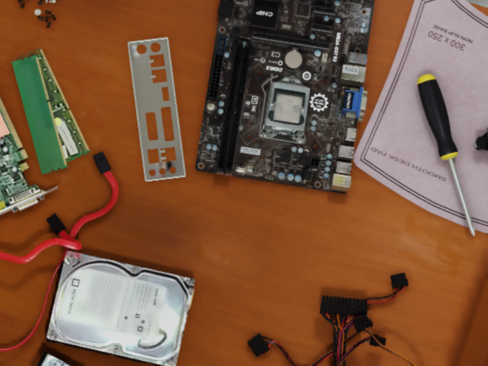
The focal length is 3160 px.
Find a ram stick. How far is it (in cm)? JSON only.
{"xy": [27, 82], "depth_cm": 356.1}
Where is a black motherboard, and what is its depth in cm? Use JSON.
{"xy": [291, 28], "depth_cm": 357.1}
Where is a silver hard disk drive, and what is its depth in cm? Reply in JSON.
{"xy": [155, 316], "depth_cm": 347.9}
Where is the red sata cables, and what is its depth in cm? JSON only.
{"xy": [57, 226], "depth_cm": 352.5}
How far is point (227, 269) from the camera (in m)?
3.524
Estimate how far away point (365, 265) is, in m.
3.523
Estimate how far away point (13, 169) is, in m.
3.533
